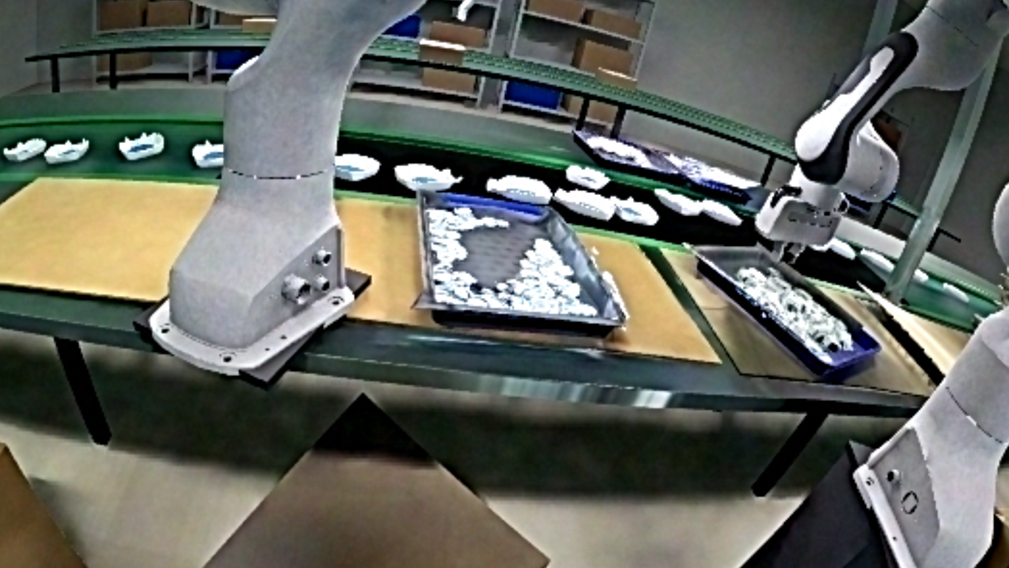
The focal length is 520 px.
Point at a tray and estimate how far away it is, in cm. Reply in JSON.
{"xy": [530, 326], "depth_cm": 55.5}
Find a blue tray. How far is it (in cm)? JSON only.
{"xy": [859, 349], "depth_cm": 72.9}
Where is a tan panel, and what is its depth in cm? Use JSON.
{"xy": [755, 359], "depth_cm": 62.5}
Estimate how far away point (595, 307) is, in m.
0.627
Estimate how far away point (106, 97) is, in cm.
117.2
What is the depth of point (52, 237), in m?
0.521
